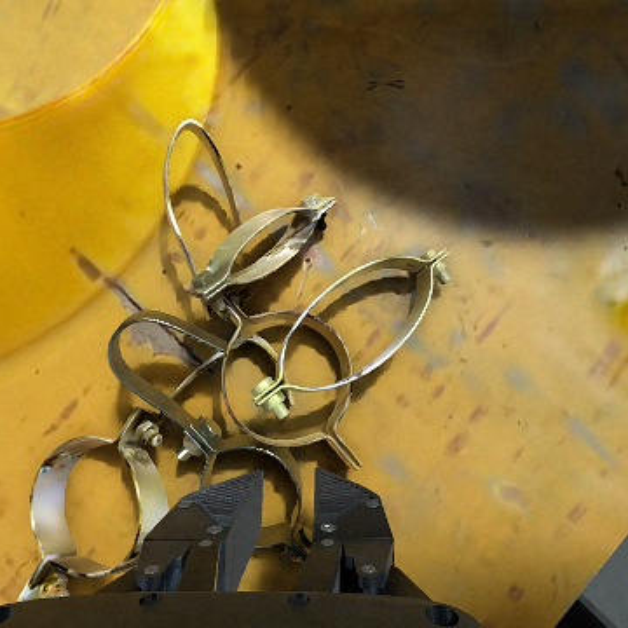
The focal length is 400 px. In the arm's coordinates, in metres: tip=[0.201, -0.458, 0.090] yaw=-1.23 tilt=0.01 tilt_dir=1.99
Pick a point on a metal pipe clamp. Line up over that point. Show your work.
Metal pipe clamp: at (197, 442)
Spot straight below the gripper: (294, 475)
Gap right in the picture ≈ -0.046 m
Gap up in the picture ≈ 0.024 m
Picture right, in the arm's axes = (cos(yaw), sin(yaw)) = (cos(-1.23), sin(-1.23)) = (0.334, -0.942)
Picture up, in the arm's axes = (-sin(yaw), cos(yaw)) = (0.942, 0.334)
Move = gap right · picture right + gap up · picture up = -0.046 · (0.334, -0.942) + 0.024 · (0.942, 0.334) = (0.007, 0.051) m
New position = tip + move = (0.201, -0.458) + (0.007, 0.051) = (0.208, -0.407) m
Length of the move = √(0.007² + 0.051²) = 0.051 m
Lined up already (within 0.02 m)? 0.051 ≥ 0.02, so no
